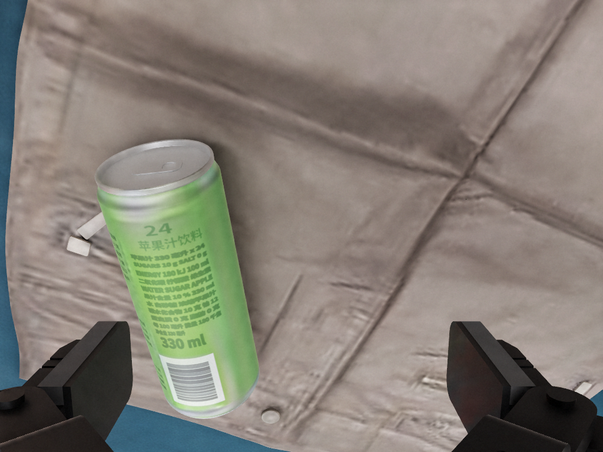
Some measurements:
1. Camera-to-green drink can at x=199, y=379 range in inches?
11.0in
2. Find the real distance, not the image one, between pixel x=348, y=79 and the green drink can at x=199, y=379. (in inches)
6.7in
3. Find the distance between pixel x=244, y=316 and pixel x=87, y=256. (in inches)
3.9in
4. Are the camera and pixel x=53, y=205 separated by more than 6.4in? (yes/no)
Yes
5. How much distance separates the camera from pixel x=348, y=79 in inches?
10.1in
